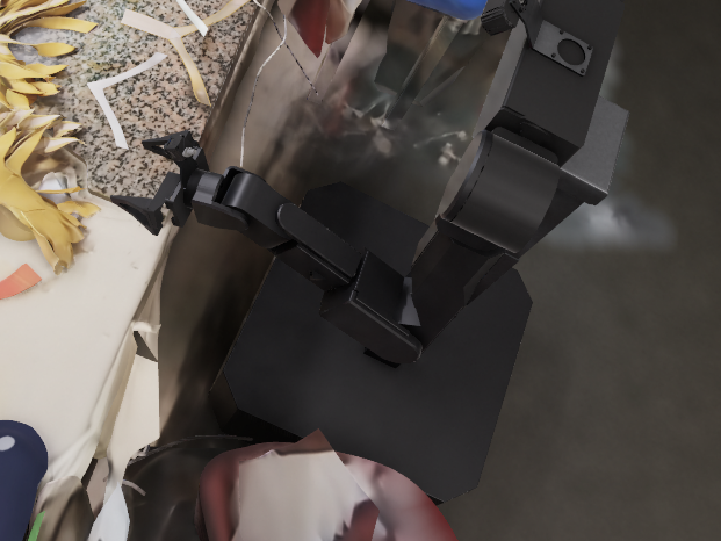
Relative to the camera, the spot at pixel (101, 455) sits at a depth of 4.3ft.
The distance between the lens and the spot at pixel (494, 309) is 7.0ft.
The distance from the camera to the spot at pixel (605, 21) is 3.9ft.
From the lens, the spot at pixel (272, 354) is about 6.3ft away.
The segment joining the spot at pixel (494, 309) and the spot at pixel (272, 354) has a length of 1.8ft.
